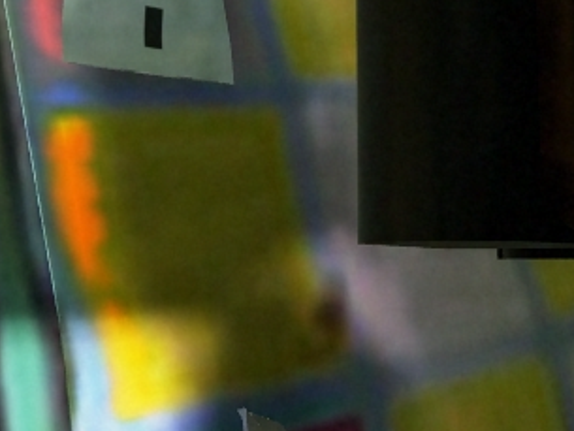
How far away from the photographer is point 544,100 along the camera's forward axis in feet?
0.16

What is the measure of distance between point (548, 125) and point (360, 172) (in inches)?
0.44

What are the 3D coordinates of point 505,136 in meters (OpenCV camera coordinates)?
(0.012, -0.004, 0.046)

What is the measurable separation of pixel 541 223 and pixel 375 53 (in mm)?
14

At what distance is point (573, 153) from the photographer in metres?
0.05

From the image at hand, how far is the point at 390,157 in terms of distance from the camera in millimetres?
48

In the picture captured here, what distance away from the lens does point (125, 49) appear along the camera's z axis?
123 millimetres

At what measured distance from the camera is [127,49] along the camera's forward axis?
12.3cm

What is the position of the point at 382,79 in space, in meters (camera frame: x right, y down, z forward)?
(0.006, -0.008, 0.048)

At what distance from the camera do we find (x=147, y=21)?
0.412ft

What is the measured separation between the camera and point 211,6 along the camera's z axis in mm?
132

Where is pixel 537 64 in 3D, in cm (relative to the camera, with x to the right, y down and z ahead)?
(1.5, -0.9, 4.8)

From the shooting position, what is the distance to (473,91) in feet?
0.15

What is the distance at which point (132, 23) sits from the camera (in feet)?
0.41
